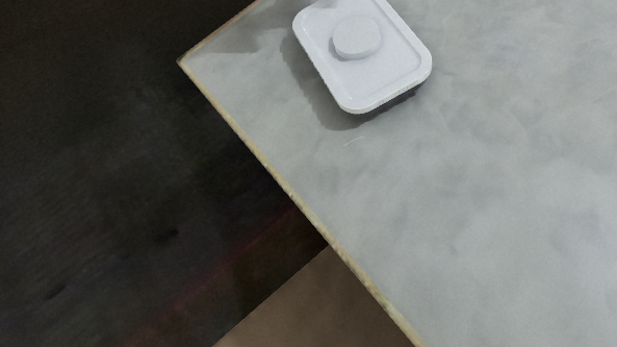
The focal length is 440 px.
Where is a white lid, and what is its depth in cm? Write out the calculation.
Location: (349, 44)
Endpoints: (319, 74), (403, 21)
Apparent size = sqrt((403 - 319)^2 + (74 - 21)^2) = 99 px
Physical size ≈ 10.6 cm
Distance = focal length * physical size / apparent size = 440 * 10.6 / 99 = 47.1 cm
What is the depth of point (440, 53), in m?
0.47
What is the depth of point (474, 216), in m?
0.38
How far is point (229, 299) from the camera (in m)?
1.16
